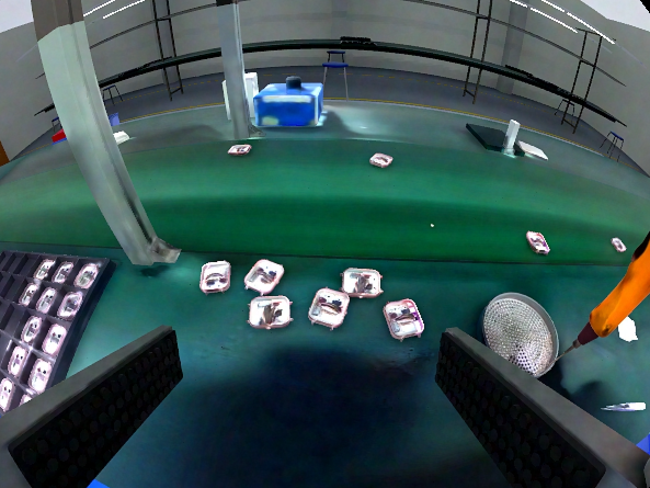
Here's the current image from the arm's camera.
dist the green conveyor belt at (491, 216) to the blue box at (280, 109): 0.564m
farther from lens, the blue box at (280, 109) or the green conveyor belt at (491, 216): The blue box
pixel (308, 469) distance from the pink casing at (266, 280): 0.223m
